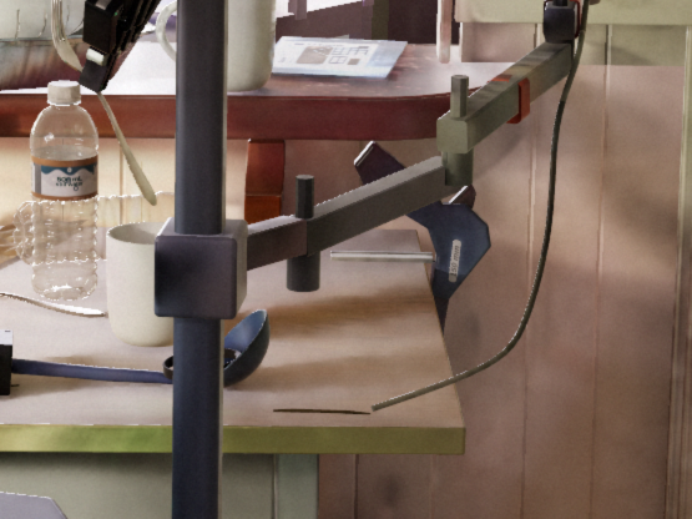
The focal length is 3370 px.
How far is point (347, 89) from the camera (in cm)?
324.3
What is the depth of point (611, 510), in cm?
349.6
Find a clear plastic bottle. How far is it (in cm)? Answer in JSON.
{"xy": [56, 144], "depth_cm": 304.3}
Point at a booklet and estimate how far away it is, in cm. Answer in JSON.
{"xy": [322, 54], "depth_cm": 338.9}
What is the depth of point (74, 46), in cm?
320.4
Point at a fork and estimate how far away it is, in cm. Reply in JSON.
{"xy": [141, 182], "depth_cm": 292.3}
